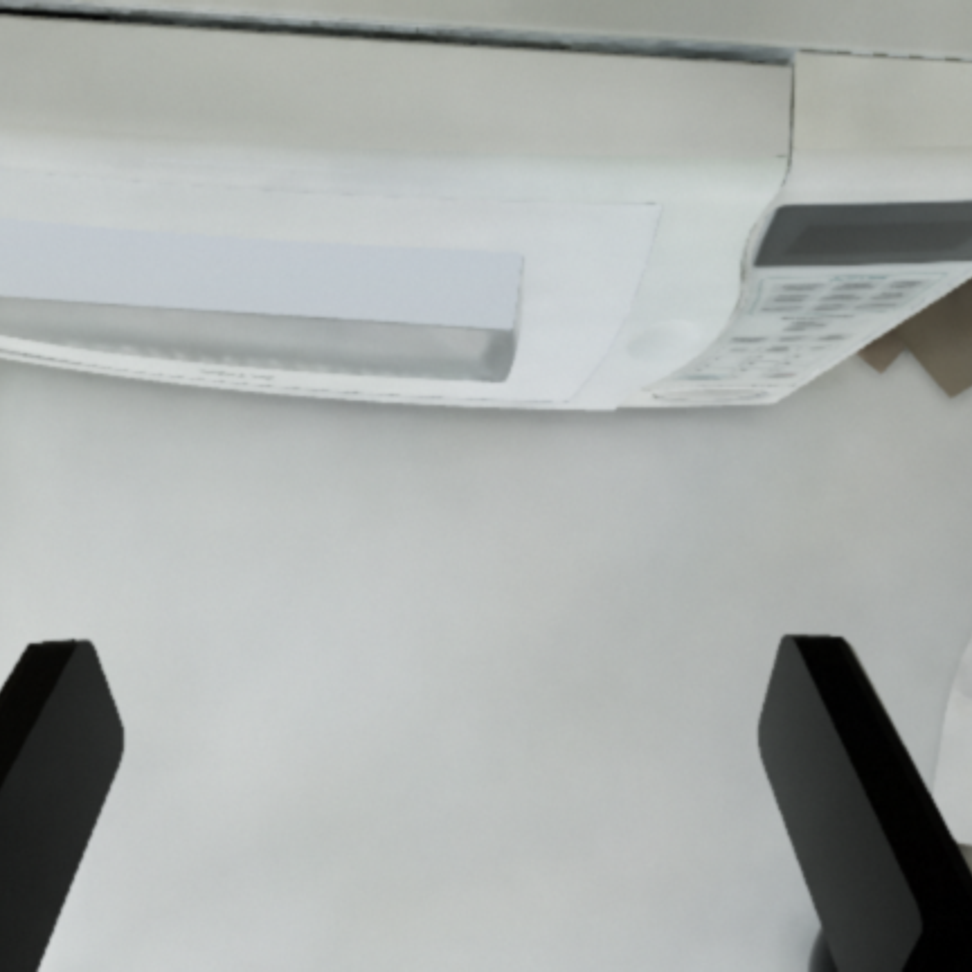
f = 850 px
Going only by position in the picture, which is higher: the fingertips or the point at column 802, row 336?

In the picture, the point at column 802, row 336 appears higher than the fingertips.

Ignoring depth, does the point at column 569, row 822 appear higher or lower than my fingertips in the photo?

The point at column 569, row 822 is lower in the photo.

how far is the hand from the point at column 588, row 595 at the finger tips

The point at column 588, row 595 is 40.9 centimeters away.

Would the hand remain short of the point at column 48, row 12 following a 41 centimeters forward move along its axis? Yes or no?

no

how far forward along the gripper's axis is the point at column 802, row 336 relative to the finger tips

Approx. 25.7 centimeters.

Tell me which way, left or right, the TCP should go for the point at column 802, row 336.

Hmm, right.

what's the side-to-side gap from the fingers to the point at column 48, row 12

Should be 11.5 centimeters to the left.

